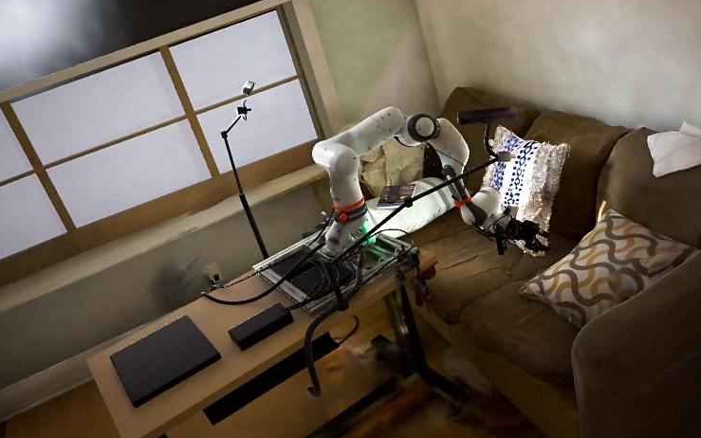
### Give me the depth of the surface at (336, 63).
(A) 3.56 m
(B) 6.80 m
(A)

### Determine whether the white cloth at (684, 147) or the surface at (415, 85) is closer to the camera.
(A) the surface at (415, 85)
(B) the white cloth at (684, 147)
(B)

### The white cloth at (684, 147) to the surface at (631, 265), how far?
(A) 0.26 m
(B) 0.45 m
(B)

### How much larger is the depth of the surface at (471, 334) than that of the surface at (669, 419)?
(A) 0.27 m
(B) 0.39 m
(B)

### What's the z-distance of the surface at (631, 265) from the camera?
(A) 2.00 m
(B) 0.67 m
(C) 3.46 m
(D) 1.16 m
(A)

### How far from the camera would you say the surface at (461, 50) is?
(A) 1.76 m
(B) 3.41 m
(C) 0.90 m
(B)

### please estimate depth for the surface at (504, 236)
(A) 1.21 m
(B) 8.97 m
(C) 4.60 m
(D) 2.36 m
(D)

